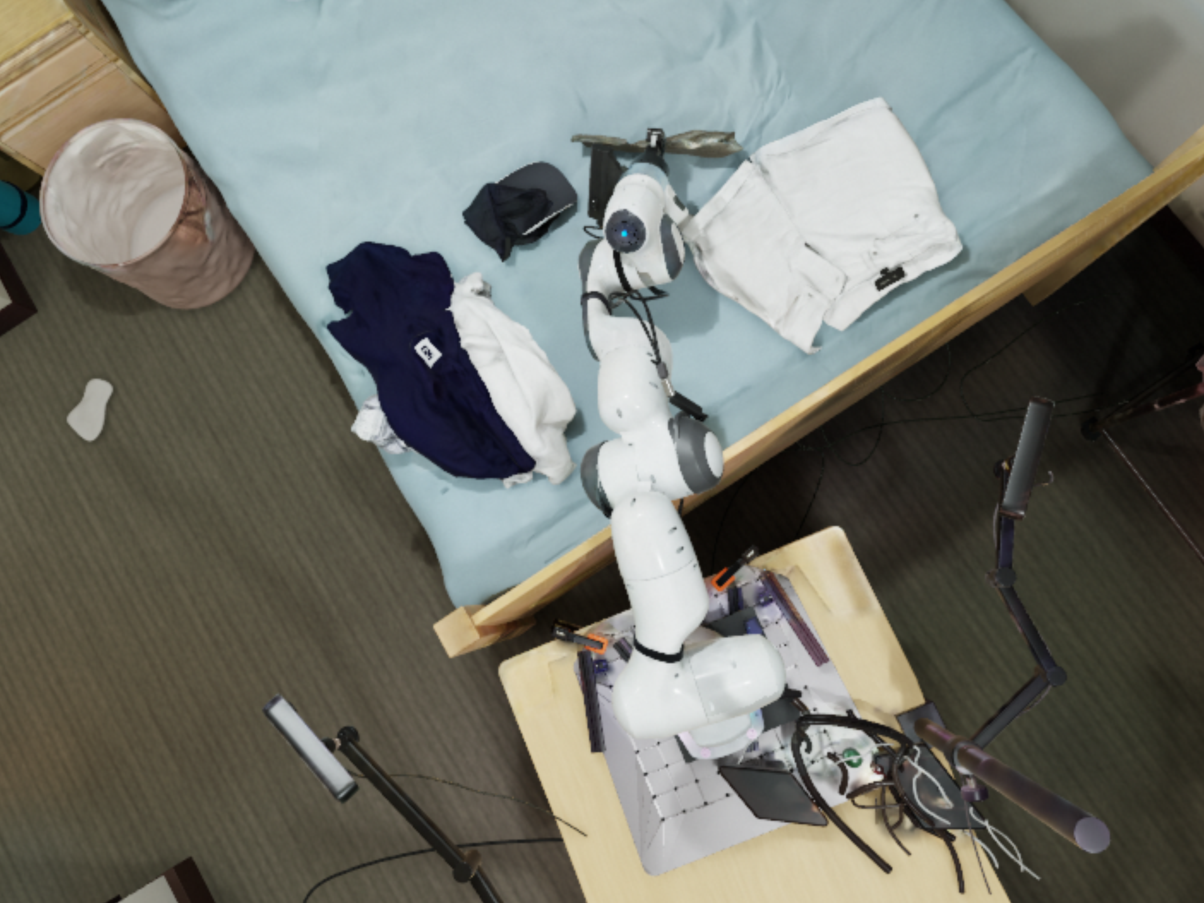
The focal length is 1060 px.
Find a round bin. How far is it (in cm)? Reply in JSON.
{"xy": [190, 252], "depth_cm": 270.9}
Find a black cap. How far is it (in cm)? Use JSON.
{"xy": [535, 208], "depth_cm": 206.3}
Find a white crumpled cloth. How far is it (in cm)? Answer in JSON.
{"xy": [533, 384], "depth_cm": 189.3}
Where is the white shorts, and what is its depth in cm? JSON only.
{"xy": [783, 215], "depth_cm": 201.5}
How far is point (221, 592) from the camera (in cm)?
286.1
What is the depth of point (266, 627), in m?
2.828
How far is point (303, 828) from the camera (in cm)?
272.3
